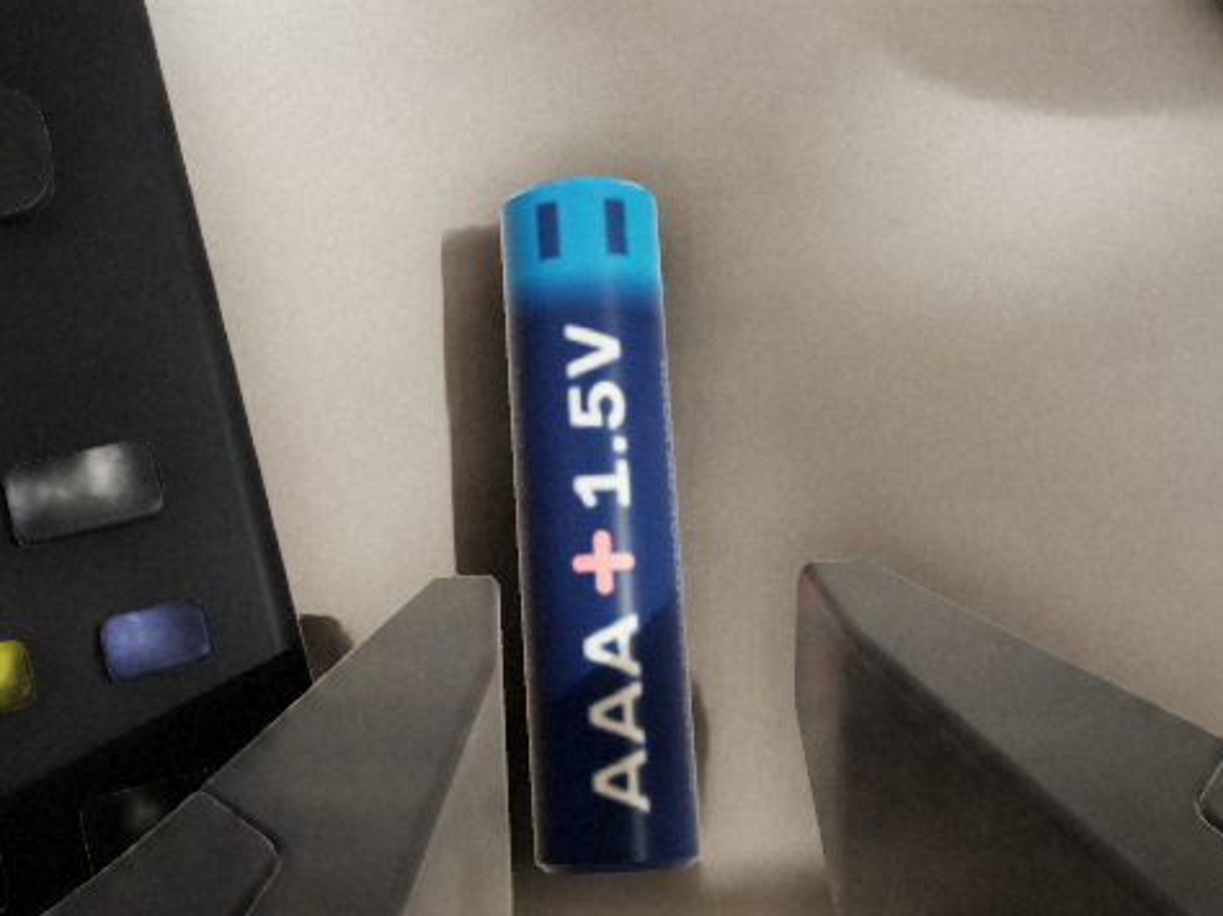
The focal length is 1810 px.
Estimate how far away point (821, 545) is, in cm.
12.8
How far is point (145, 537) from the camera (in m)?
0.108
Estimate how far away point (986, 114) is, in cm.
13.3
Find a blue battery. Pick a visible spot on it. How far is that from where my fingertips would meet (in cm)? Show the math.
Where the fingertips would meet: pixel (648, 651), depth: about 11.2 cm
Blue battery: pixel (633, 581), depth: about 11.7 cm
Ahead = object depth - fingertip depth = 11.7 - 11.2 = 0.5 cm
Right of the fingertips: about -0.1 cm
Down from the fingertips: about -0.4 cm
Straight-line distance = sqrt(ahead^2 + right^2 + down^2) = sqrt(0.5^2 + (-0.1)^2 + (-0.4)^2) = 0.6 cm
